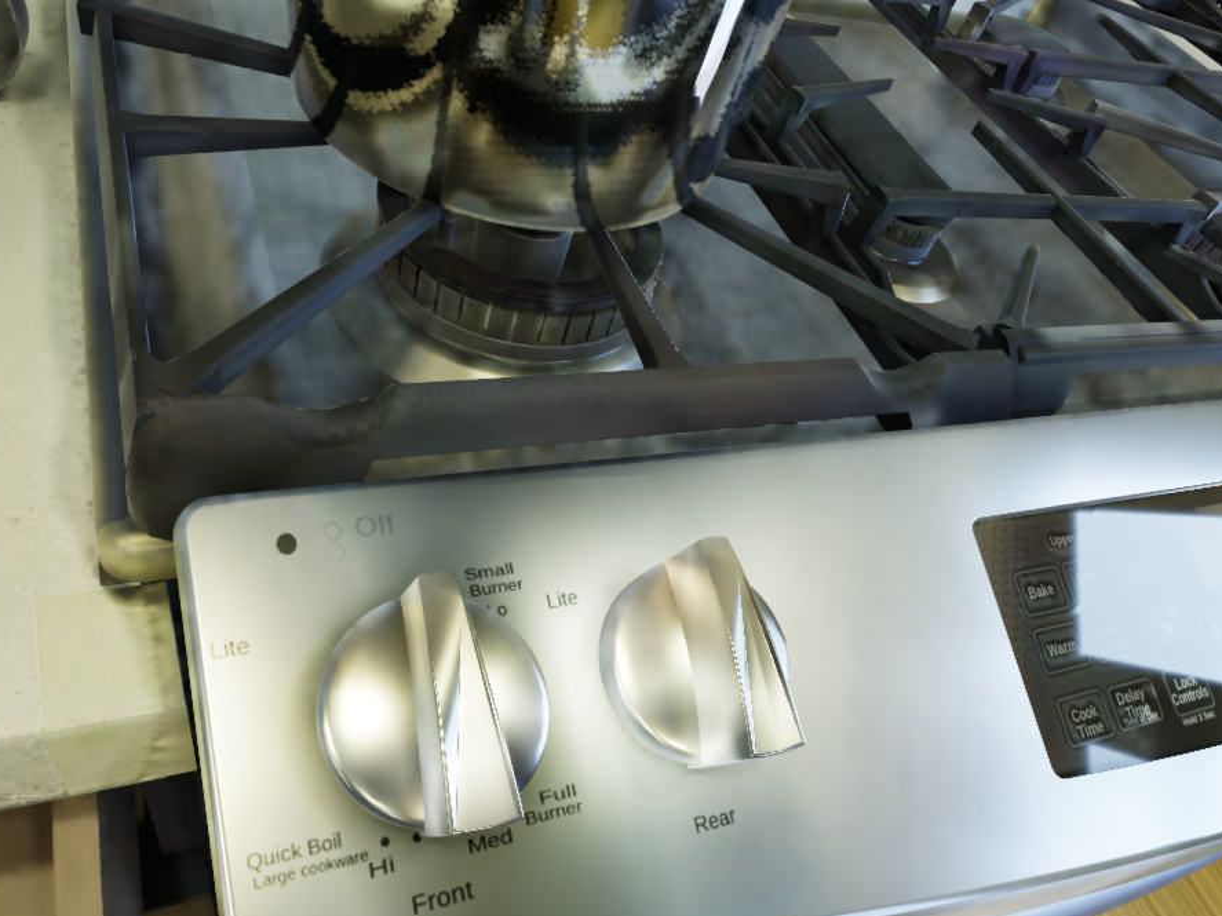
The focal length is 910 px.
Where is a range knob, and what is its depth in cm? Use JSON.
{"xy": [732, 671], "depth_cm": 20.5}
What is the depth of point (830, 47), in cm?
66.4
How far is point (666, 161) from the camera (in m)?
0.285
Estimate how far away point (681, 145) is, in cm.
28.3
